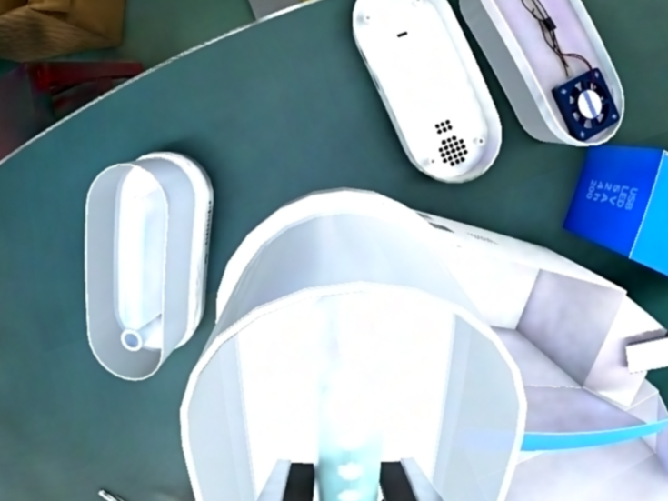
(1) Looking at the gripper, is the white vented cover at (443,111) off to its left or its right?
Solution: right
(2) Looking at the gripper, is the white housing at (504,27) off to its left or its right?
Solution: right
(3) Looking at the gripper, is the blue white box at (637,190) off to its left or its right?
Solution: right
(4) What's the end-effector-frame vertical offset between the gripper's line and the white vented cover at (443,111)?
Solution: up: 21.4 centimeters
